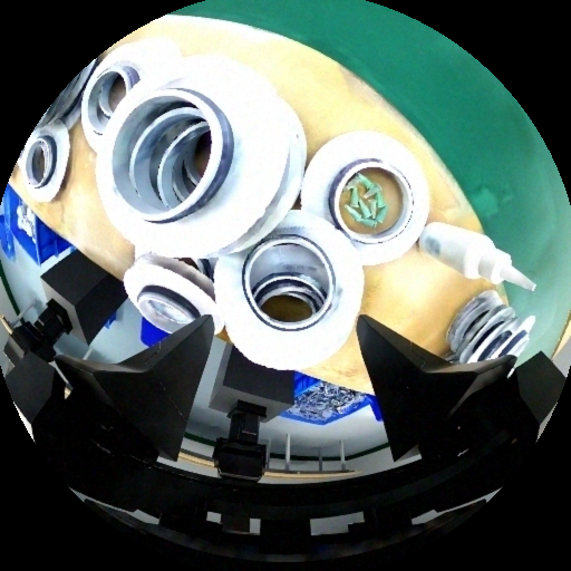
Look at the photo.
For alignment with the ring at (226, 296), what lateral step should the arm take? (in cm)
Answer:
4.3cm to the left.
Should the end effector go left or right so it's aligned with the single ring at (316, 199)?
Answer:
Right.
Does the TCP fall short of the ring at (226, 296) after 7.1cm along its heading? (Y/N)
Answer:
N.
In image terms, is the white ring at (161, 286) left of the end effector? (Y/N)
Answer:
Y.
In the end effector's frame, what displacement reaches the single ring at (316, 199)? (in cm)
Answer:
2.3cm to the right, 6.2cm up, 6.8cm forward.
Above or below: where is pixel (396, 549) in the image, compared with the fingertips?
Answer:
Below.
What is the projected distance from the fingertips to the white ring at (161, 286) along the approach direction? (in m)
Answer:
Approximately 0.048m.
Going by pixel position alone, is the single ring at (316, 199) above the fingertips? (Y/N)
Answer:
Y.
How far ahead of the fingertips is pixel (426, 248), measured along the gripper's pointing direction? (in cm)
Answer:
Approximately 5.6cm.
